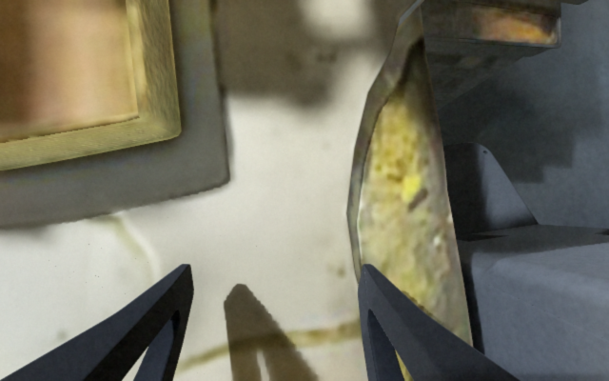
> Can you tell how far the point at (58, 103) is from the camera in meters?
0.095m
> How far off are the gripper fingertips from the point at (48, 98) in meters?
0.089m
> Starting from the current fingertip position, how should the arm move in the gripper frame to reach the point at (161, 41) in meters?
left: 0.044m; up: 0.071m; forward: 0.053m
